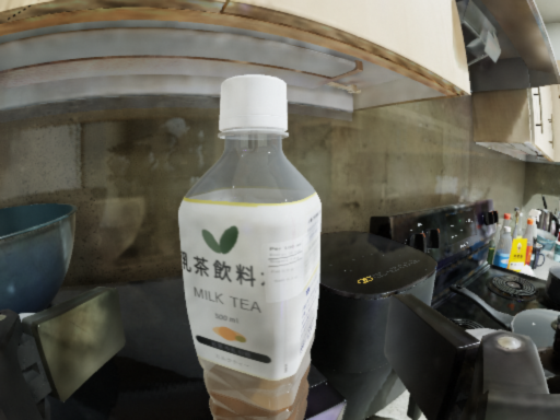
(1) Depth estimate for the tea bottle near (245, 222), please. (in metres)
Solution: 0.096 m
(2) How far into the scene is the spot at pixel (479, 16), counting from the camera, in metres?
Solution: 0.502 m
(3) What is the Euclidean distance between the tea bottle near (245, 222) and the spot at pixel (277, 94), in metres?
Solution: 0.056 m
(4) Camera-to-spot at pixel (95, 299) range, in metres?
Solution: 0.062 m
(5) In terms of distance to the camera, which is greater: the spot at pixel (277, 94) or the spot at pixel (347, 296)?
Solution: the spot at pixel (347, 296)
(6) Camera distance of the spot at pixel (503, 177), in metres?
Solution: 1.263 m
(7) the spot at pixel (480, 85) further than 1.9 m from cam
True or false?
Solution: false
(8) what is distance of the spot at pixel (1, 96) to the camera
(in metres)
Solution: 0.256 m
